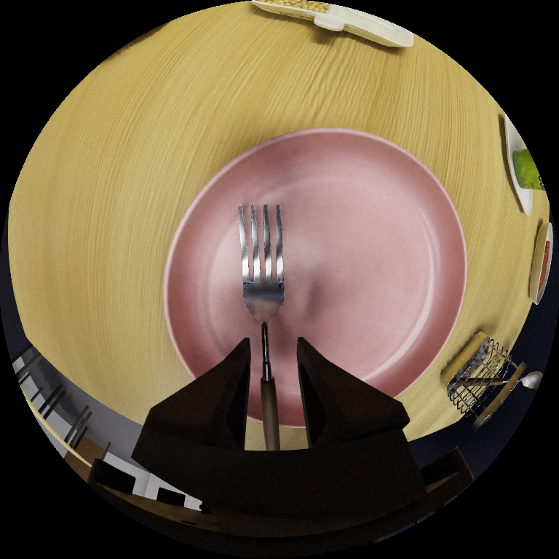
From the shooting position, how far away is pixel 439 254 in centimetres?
11.1

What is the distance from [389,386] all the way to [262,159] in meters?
0.19

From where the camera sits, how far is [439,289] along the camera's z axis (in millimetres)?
119

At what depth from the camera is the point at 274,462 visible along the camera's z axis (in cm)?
2.9

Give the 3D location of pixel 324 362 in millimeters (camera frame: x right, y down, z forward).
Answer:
(19, 35, 74)

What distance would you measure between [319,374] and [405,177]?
11.9 cm

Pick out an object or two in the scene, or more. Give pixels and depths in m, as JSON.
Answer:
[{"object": "fork", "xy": [254, 294], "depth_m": 0.113}]

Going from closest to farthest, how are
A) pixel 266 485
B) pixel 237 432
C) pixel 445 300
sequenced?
pixel 266 485, pixel 237 432, pixel 445 300

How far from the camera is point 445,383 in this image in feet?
0.53

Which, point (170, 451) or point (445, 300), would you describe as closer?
point (170, 451)

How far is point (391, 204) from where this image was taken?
0.10 metres

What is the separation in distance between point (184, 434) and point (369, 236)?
0.13 m

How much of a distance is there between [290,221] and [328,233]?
0.02 m

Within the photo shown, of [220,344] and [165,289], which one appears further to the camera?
[220,344]

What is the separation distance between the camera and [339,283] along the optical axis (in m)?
0.12

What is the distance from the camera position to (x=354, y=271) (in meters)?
0.12

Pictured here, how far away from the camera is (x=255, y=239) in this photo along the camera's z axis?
0.341 feet

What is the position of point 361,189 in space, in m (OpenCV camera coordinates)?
(0.050, -0.055, 0.102)
